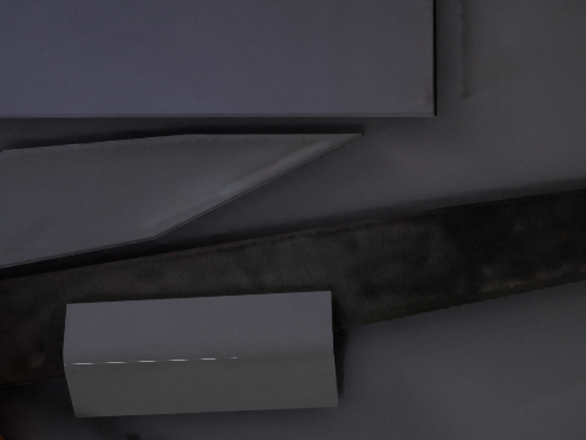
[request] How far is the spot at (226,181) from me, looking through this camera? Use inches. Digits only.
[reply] 11.5
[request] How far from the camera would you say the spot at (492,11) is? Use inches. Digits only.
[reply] 11.6
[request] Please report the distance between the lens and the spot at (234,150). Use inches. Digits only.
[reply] 11.5
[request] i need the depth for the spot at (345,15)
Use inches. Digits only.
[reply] 11.5
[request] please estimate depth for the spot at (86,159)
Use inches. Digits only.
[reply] 11.6
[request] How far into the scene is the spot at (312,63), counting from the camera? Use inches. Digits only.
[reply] 11.5
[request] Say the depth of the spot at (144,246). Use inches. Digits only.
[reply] 11.6
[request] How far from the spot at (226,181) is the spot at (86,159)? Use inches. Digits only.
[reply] 1.1
